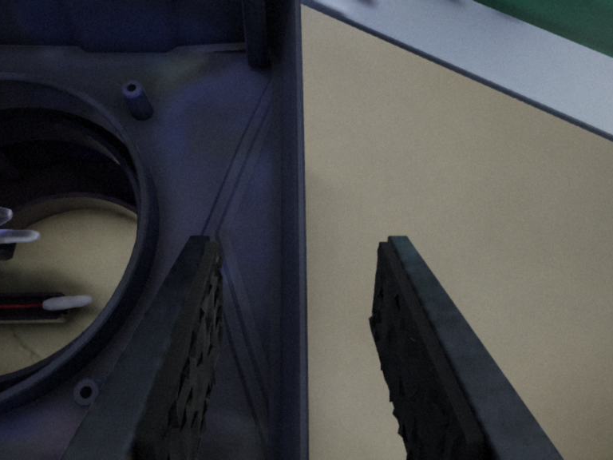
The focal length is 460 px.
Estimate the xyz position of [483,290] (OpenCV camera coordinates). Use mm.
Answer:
(83, 28, 222)

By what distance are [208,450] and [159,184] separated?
0.080 m

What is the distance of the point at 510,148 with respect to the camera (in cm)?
25.1

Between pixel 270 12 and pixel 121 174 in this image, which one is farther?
pixel 121 174

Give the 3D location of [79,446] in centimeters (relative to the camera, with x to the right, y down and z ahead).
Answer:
(-2.4, 2.2, 4.7)

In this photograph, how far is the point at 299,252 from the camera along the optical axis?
0.352 feet

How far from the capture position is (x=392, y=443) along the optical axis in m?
0.195

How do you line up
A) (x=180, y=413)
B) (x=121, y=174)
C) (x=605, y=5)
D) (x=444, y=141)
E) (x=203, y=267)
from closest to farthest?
(x=180, y=413)
(x=203, y=267)
(x=121, y=174)
(x=444, y=141)
(x=605, y=5)

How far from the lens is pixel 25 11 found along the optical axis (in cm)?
15.3

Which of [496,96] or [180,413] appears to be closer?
[180,413]

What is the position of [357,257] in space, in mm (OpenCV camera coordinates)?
(24, 13, 225)

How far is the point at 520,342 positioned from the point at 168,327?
19.2cm

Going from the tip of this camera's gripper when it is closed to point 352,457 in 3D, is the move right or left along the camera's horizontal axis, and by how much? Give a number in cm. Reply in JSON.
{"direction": "right", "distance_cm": 2.1}

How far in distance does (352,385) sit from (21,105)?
0.171m

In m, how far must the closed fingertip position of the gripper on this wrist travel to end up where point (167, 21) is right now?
0.110

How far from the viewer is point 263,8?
0.142 m

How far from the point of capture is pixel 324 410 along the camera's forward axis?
199 mm

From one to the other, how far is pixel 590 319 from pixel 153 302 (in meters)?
0.215

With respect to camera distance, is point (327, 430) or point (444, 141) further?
point (444, 141)

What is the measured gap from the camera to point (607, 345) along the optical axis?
0.704 ft

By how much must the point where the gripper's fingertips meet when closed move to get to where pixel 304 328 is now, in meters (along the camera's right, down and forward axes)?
(0.001, 0.009, 0.000)

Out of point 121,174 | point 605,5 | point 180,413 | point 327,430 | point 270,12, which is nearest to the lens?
point 180,413

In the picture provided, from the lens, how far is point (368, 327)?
0.213 meters

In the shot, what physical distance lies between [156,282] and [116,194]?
0.108 metres

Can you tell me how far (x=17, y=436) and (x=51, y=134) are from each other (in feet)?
0.415

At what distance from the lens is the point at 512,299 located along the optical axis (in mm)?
220

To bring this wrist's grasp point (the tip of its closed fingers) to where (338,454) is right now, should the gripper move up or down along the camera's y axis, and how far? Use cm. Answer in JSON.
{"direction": "down", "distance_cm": 8.1}
